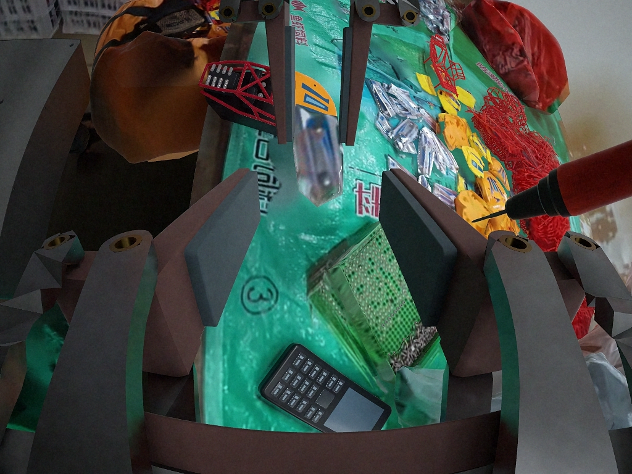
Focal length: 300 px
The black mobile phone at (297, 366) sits 8.7 inches from the camera.
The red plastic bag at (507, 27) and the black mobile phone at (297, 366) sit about 27.6 inches from each other.
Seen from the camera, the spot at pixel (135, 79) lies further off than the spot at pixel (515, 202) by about 8.7 inches.
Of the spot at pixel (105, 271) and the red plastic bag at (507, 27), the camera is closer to the spot at pixel (105, 271).
